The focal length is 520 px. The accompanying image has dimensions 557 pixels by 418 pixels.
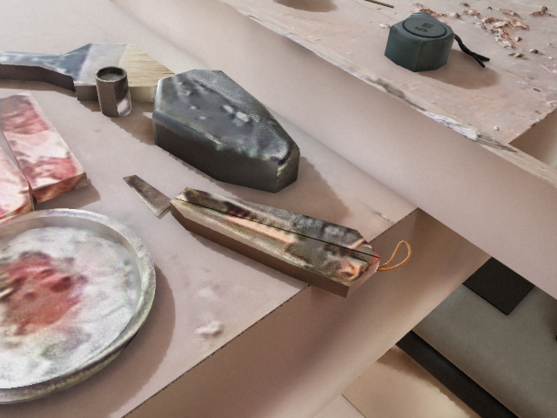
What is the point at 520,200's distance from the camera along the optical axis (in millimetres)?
373

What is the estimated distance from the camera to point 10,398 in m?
0.29

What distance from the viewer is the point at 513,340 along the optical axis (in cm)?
104.6

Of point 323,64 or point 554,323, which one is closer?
point 323,64

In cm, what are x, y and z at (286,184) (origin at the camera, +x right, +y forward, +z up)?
(0.7, 45.4, 2.2)

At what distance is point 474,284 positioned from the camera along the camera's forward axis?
3.728 ft

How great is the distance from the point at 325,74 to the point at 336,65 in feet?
0.06

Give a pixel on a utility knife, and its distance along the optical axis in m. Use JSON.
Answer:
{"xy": [325, 229], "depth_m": 0.402}

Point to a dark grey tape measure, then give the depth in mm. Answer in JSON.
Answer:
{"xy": [416, 52], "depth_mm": 611}

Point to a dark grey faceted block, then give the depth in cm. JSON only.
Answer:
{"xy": [223, 149], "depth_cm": 43.3}

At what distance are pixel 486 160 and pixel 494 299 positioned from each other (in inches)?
32.49

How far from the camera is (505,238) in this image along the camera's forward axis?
39.7cm

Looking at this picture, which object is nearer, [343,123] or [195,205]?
[195,205]

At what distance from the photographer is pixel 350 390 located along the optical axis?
115.6 centimetres

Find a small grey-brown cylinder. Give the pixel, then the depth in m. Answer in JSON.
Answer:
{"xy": [115, 104], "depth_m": 0.505}

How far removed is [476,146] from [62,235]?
31.5cm

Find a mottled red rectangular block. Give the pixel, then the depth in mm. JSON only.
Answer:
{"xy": [20, 130], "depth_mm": 466}

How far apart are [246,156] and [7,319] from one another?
210mm

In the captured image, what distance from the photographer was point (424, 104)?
414 millimetres

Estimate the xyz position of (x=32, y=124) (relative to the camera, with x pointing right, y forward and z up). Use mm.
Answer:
(-224, 474, 77)

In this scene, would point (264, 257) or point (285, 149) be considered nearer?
point (264, 257)

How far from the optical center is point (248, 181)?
0.45 meters
